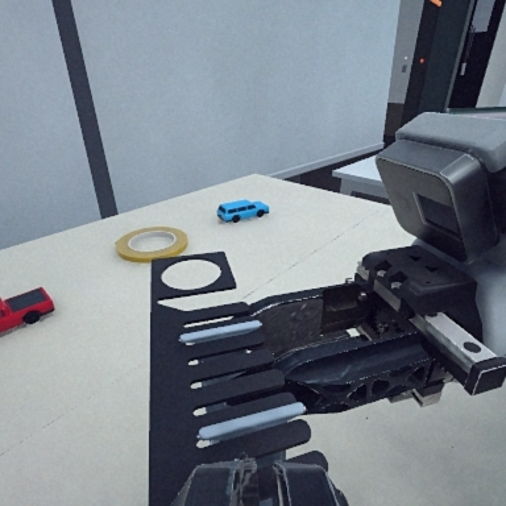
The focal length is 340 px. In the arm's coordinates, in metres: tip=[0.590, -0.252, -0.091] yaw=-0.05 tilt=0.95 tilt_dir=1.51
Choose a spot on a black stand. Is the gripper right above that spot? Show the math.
Black stand: pixel (171, 457)
Where the gripper would land: (260, 485)
Gap right in the image: about -0.023 m
Gap up in the image: about 0.007 m
Image right, in the arm's axes = (cos(yaw), sin(yaw)) = (cos(-0.05), sin(-0.05)) = (0.999, -0.050)
Image up, in the arm's axes = (-sin(yaw), cos(yaw)) = (0.050, 0.999)
Move = gap right * image right + gap up * image up = -0.023 * (0.999, -0.050) + 0.007 * (0.050, 0.999) = (-0.023, 0.008) m
New position = tip + move = (0.590, -0.252) + (-0.023, 0.008) = (0.567, -0.244) m
Distance to move = sqrt((-0.023)^2 + 0.008^2) = 0.024 m
Lined up (within 0.02 m)? 0.024 >= 0.02, so no
